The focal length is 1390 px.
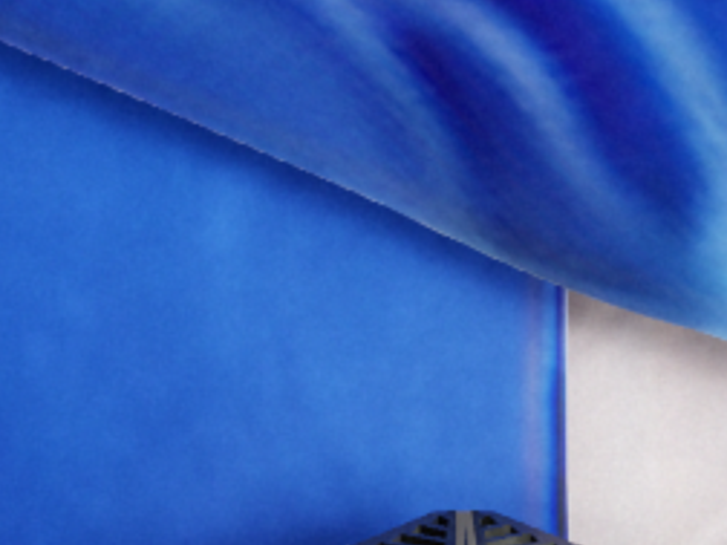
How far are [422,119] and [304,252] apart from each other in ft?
0.095

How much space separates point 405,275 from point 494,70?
1.40 inches

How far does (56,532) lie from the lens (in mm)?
201

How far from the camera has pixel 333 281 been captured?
0.694 ft

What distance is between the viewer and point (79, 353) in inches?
8.23

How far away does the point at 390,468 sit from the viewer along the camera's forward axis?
0.204 meters

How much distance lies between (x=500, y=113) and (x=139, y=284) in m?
0.060

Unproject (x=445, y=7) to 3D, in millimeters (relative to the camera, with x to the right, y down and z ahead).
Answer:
(11, -36, 193)

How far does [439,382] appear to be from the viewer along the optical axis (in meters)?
0.208

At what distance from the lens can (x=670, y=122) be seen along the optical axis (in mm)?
190

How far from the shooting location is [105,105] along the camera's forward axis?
0.221 metres

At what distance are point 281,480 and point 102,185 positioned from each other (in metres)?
0.053

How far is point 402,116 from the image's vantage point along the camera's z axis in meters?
0.200

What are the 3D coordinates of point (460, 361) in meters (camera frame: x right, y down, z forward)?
(0.015, 0.013, 0.208)

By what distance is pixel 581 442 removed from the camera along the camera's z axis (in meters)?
0.207

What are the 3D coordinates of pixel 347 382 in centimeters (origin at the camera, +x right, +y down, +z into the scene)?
(-0.2, 1.6, 20.8)
